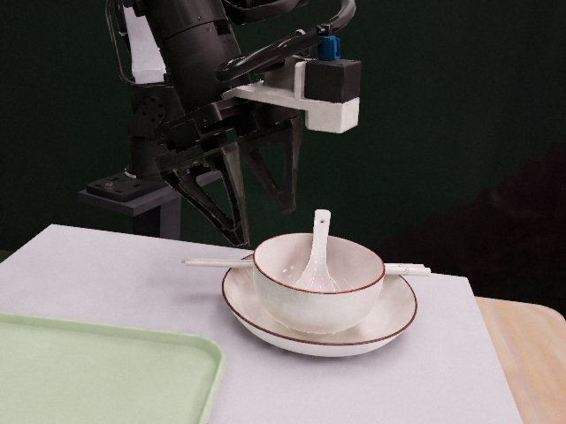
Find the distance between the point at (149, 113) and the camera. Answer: 80.3 cm
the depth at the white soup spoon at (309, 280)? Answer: 55.7 cm
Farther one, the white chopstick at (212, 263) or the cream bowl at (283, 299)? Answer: The white chopstick
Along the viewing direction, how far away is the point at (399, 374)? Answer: 50.2 cm
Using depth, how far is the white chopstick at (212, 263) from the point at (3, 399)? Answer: 22.0 cm
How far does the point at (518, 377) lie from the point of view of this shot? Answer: 54.9 cm
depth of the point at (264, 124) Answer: 44.4 cm
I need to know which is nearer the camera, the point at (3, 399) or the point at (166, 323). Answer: The point at (3, 399)
